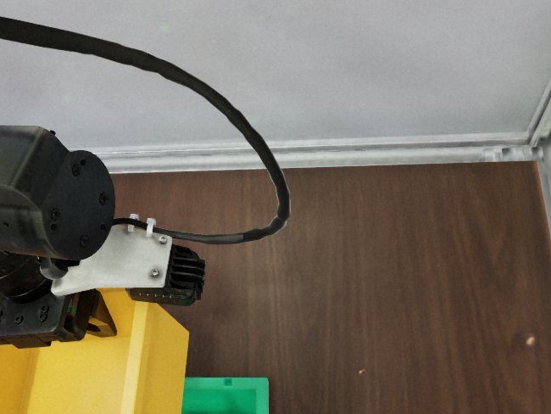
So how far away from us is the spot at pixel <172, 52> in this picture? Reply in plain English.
The depth is 73.9 centimeters.

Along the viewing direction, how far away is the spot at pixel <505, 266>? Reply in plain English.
It's roughly 72.2 centimeters from the lens.

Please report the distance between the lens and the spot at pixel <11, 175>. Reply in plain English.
It's roughly 31.1 centimeters from the lens.

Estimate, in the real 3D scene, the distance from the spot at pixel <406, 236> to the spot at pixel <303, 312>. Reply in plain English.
They're about 13.6 centimeters apart.

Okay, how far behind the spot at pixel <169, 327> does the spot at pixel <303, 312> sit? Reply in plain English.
Estimated 21.6 centimeters.

